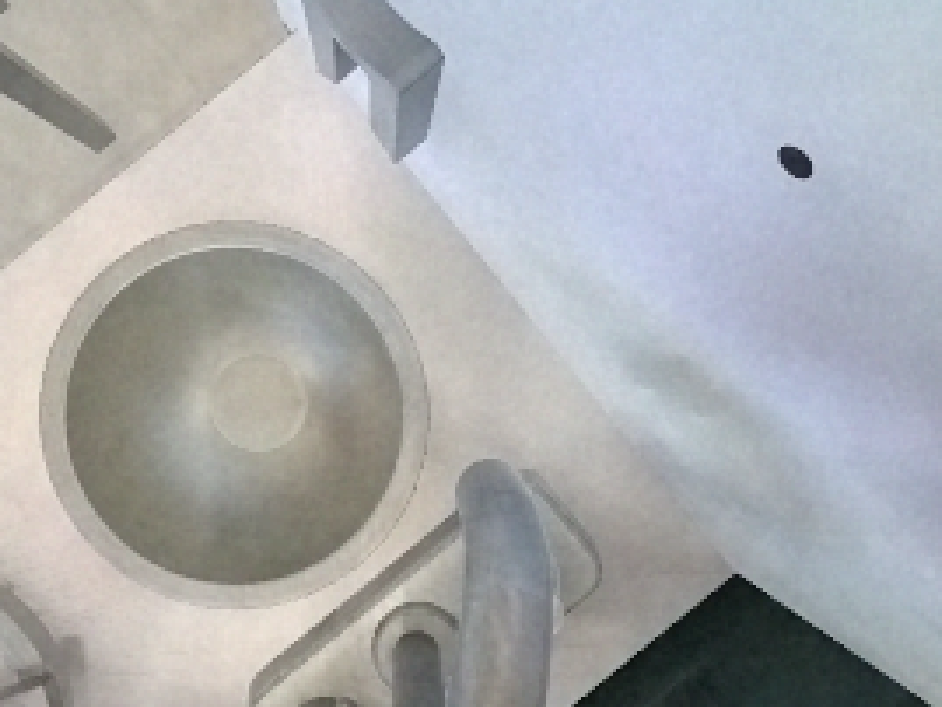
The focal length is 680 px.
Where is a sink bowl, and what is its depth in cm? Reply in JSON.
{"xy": [155, 400], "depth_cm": 33.1}
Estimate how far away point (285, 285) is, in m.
0.32
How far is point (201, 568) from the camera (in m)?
0.29
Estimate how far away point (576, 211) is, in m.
0.15
